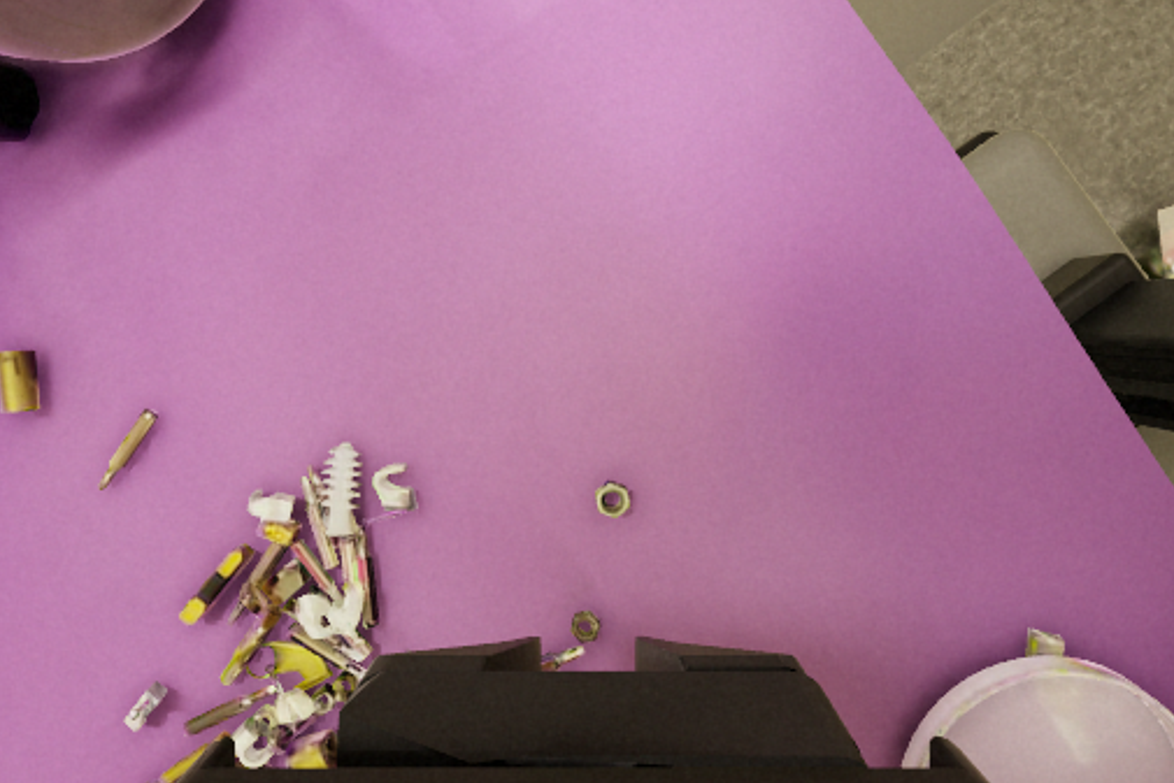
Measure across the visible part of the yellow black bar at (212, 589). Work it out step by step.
True size ≈ 2.9 cm
Edge pixels: (186, 622), (248, 544)
Size in pixels = sqrt((248 - 186)^2 + (622 - 544)^2) = 100 px
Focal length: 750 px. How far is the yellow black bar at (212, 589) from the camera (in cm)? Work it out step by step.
Distance = focal length * true size / size in pixels = 750 * 2.9 / 100 = 21.8 cm
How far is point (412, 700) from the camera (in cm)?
10.7
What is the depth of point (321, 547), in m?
0.234
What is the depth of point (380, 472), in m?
0.233
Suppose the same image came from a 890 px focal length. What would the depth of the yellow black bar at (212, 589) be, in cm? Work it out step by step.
Distance = focal length * true size / size in pixels = 890 * 2.9 / 100 = 25.8 cm
